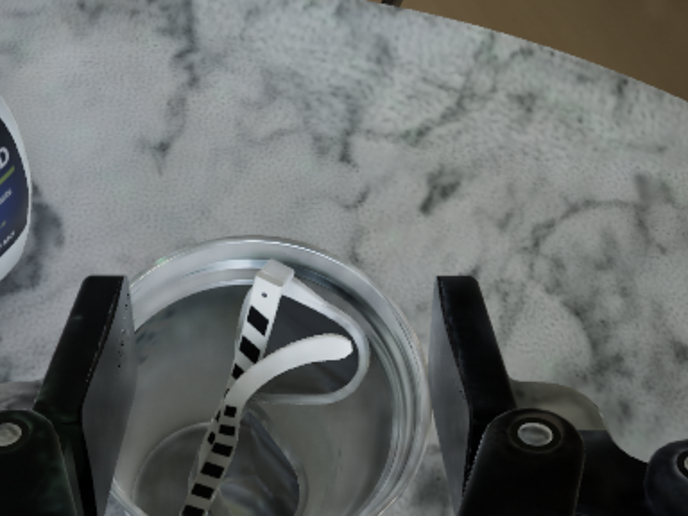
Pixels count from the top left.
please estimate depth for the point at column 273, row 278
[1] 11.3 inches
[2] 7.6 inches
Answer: [1] 11.3 inches
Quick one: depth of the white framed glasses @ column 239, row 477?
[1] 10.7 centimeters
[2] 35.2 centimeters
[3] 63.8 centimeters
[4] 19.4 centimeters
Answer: [2] 35.2 centimeters
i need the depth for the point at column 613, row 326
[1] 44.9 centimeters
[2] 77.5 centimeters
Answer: [1] 44.9 centimeters
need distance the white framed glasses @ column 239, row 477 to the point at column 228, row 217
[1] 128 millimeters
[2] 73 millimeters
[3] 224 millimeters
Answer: [1] 128 millimeters
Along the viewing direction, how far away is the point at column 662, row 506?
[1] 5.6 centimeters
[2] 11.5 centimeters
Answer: [2] 11.5 centimeters
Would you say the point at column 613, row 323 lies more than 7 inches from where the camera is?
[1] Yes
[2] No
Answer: [1] Yes
